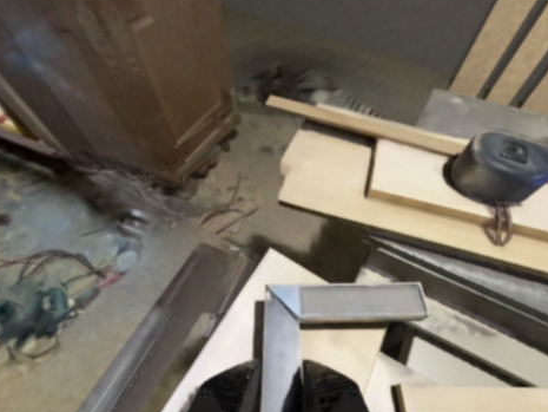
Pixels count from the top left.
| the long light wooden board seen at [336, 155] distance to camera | 38 centimeters |
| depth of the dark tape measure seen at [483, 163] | 26 centimeters |
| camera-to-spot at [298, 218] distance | 141 centimeters |
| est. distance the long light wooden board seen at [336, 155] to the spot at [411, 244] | 17 centimeters |
